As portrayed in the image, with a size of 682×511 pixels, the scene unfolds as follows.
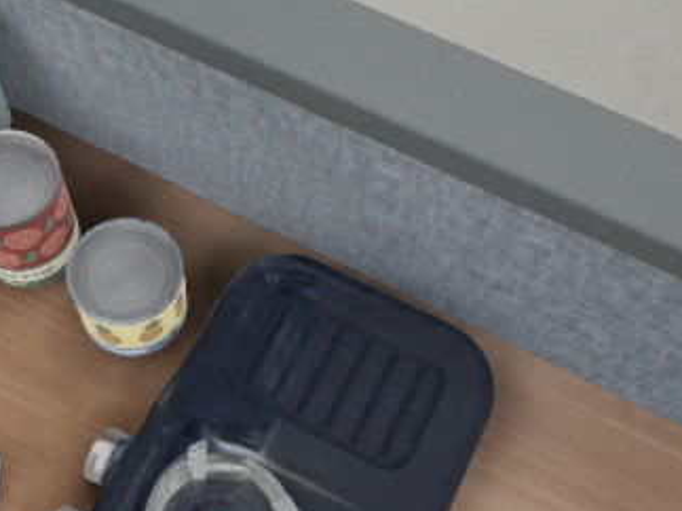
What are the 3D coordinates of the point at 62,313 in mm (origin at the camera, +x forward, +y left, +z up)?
(588, 165, -34)

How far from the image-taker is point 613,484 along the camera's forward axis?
0.576 m

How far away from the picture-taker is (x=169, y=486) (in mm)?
504

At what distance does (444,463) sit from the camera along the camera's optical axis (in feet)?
1.726

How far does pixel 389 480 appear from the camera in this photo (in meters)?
0.520

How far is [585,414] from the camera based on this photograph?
0.591 m

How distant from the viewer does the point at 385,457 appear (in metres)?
0.529

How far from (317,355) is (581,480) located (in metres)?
0.164

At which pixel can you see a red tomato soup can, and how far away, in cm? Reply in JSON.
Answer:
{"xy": [3, 252], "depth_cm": 54.8}

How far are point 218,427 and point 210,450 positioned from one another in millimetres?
13

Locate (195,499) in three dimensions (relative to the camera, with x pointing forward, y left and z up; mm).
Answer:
(506, 74, -123)

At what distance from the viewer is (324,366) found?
0.544 m

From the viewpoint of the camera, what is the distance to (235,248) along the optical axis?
0.616 m
